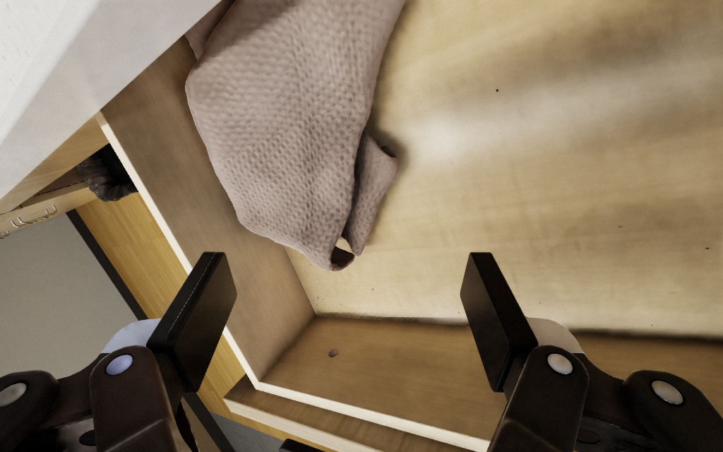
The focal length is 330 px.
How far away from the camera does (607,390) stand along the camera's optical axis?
72mm

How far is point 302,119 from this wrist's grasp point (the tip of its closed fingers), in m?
0.125

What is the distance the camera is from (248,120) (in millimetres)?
220

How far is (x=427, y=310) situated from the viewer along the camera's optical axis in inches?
11.21

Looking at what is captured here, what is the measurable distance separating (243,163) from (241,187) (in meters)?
0.025

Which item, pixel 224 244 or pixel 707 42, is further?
pixel 224 244

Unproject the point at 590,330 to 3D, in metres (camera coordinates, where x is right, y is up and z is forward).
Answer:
(0.155, -0.071, 0.222)

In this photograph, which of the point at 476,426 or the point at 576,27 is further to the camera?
the point at 476,426

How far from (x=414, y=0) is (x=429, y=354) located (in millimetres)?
241

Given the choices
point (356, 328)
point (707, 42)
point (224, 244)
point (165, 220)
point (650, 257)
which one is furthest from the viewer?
point (356, 328)

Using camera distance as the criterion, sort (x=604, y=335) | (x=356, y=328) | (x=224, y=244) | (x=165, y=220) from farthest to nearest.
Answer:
(x=356, y=328), (x=224, y=244), (x=165, y=220), (x=604, y=335)

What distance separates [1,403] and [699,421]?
0.439 ft

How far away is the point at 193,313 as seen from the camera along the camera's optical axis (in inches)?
3.47

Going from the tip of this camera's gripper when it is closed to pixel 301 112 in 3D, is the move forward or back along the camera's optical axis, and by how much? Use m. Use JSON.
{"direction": "forward", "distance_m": 0.087}

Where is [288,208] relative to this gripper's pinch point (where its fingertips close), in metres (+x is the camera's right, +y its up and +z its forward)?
(-0.052, 0.023, 0.127)

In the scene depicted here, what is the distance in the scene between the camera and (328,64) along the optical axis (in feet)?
0.632

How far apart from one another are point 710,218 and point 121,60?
0.276 m

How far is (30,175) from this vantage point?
470 mm

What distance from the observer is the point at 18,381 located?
68 mm

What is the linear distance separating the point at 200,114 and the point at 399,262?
0.605 feet

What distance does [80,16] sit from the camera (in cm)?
8.9

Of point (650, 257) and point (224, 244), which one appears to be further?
point (224, 244)

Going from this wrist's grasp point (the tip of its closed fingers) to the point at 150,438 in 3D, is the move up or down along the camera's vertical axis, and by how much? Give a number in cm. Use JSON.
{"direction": "down", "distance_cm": 2.6}

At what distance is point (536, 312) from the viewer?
235 mm

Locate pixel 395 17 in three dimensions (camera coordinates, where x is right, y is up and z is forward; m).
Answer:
(0.017, 0.109, 0.170)

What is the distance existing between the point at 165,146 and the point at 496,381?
27.3cm

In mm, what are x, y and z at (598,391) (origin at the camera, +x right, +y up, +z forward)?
(52, -36, 72)
